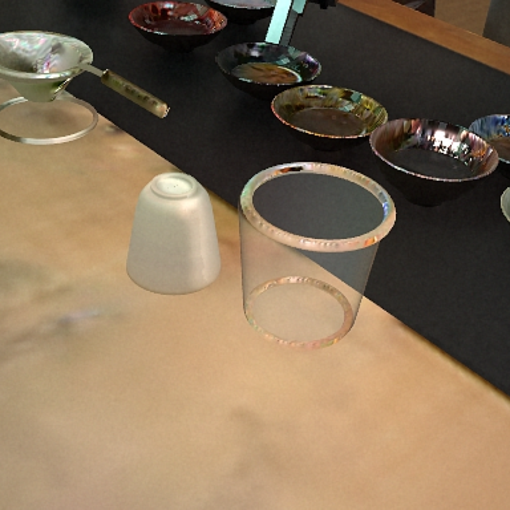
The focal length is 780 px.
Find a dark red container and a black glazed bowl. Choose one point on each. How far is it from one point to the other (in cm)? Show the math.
Dark red container: pixel (181, 28), depth ≈ 70.3 cm
Black glazed bowl: pixel (275, 71), depth ≈ 64.6 cm
Offset in the image plane ≈ 10.1 cm
Depth offset = 70.3 − 64.6 = 5.7 cm
Total distance = √(offset in the image plane² + depth offset²) = √(10.1² + 5.7²) = 11.6 cm
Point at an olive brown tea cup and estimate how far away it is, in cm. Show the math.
Location: (294, 110)
Opposite edges: (276, 118), (387, 118)
Size in pixels = 387 − 276 = 111 px
Real size ≈ 8.2 cm
Distance = focal length × real size / size in pixels = 780 × 8.2 / 111 = 57.6 cm
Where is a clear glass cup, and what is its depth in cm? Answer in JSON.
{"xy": [294, 259], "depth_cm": 35.3}
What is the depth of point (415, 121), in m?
0.544
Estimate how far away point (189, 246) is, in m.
0.411
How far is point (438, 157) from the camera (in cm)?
53.9
